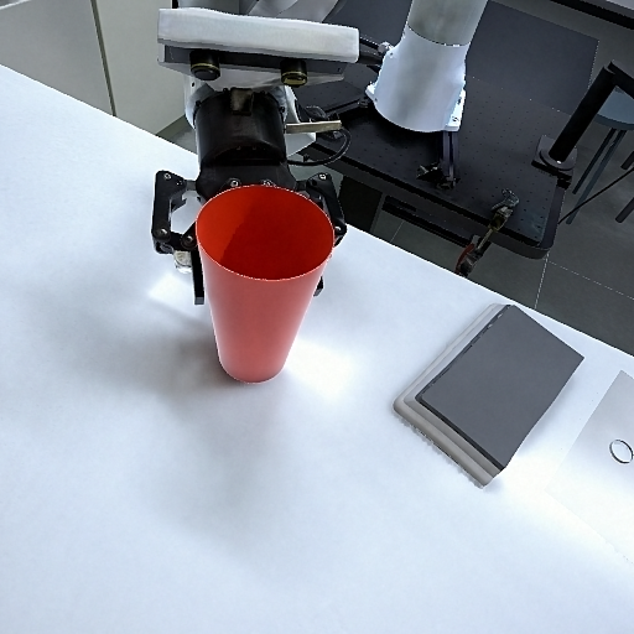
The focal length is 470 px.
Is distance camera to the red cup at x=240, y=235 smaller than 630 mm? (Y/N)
Y
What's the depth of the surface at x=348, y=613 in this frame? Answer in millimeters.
310
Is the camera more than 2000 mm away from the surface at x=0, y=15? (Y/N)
N
